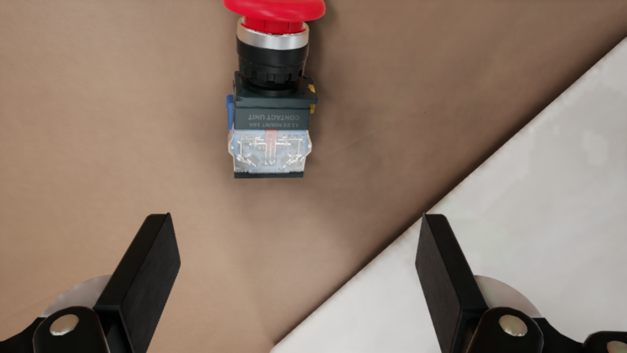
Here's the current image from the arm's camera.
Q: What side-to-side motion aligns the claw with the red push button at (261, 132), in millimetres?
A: 17 to the left
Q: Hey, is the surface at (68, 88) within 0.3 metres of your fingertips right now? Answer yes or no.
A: Yes.
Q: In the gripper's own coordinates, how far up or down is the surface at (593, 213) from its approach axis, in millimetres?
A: 21 down
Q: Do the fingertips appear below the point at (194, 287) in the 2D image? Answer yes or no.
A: No.
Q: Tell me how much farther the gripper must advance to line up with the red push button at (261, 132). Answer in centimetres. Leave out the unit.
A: 5.3
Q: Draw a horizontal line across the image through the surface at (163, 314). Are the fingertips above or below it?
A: Above.
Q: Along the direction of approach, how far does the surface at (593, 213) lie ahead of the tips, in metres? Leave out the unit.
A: 0.034
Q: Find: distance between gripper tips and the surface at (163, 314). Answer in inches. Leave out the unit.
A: 6.9
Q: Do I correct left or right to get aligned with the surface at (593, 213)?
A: right
